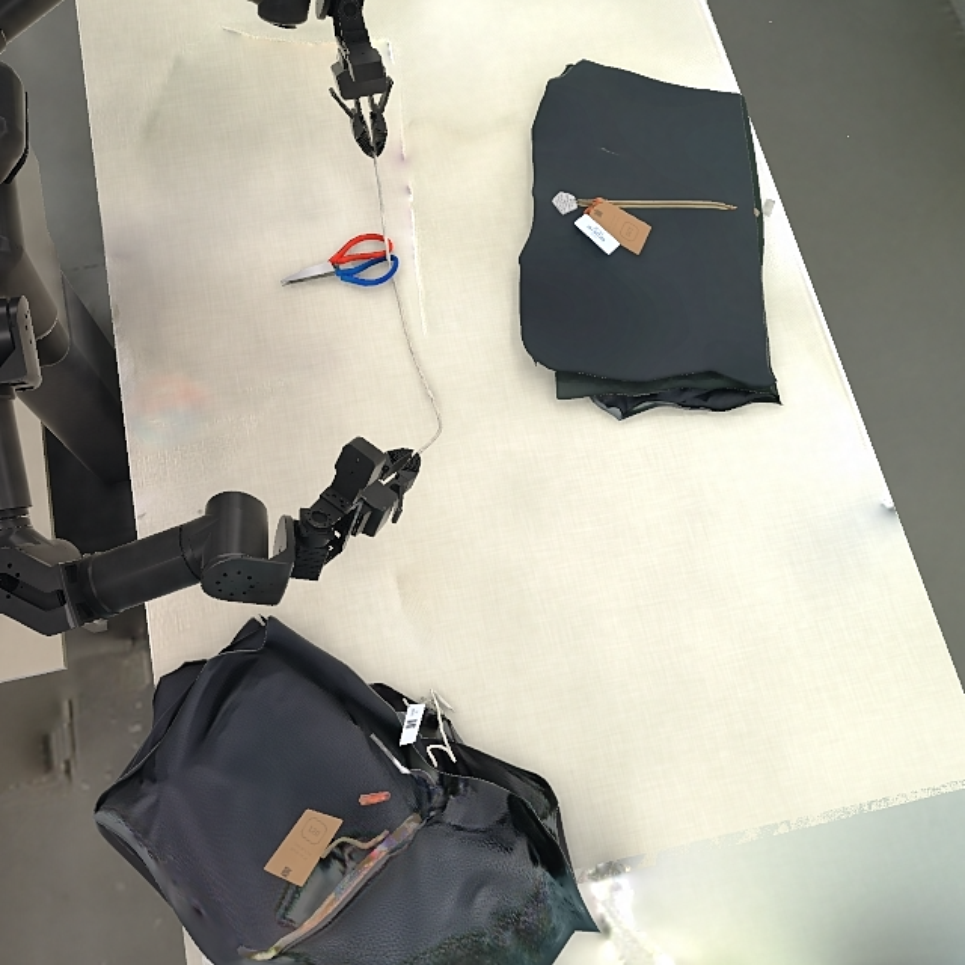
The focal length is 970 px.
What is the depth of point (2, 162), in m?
1.141
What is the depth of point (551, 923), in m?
1.249
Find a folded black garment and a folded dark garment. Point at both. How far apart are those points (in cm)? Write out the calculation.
Folded black garment: at (251, 781), depth ≈ 129.9 cm
Folded dark garment: at (655, 178), depth ≈ 169.8 cm
Offset across the image ≈ 111.5 cm
Depth offset = 169.8 − 129.9 = 39.9 cm
Straight-line distance = √(offset across the image² + depth offset²) = √(111.5² + 39.9²) = 118.4 cm
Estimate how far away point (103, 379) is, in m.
1.715
